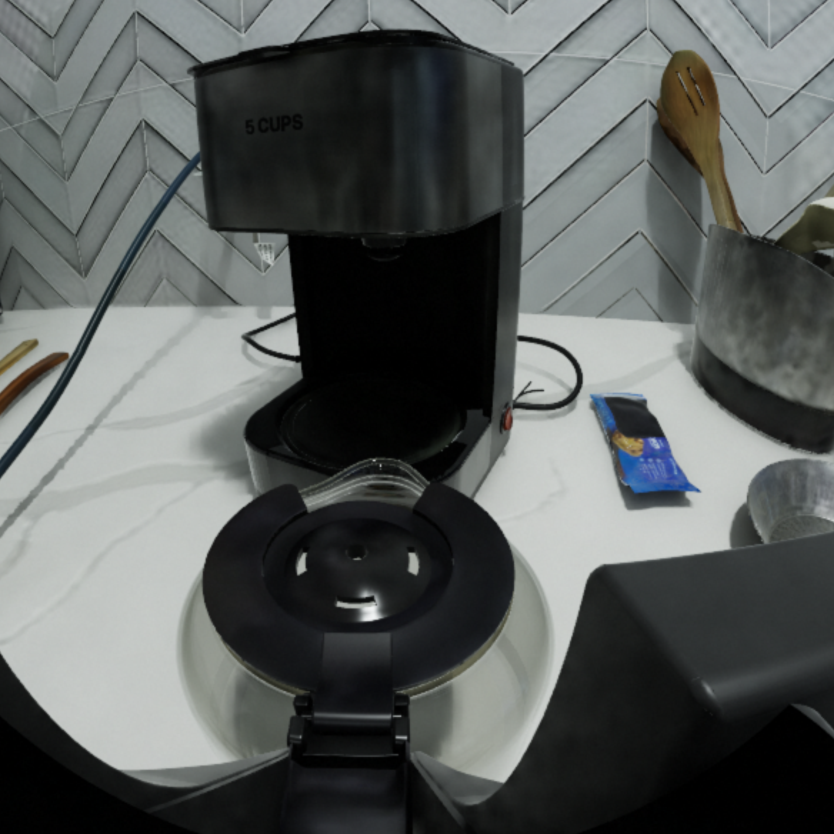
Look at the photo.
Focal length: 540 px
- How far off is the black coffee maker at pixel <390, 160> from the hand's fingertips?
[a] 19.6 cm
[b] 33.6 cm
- a
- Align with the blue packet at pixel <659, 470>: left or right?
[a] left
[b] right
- b
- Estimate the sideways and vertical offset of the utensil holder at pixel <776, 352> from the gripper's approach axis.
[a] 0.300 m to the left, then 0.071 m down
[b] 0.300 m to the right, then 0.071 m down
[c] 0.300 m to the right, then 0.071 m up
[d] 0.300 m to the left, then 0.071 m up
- c
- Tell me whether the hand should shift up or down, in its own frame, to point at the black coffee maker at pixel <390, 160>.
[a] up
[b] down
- a
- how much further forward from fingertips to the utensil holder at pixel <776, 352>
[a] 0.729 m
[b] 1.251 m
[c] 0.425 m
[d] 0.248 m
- d
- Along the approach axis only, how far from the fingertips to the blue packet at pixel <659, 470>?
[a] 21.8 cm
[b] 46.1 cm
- a
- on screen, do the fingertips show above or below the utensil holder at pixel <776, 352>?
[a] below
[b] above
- a
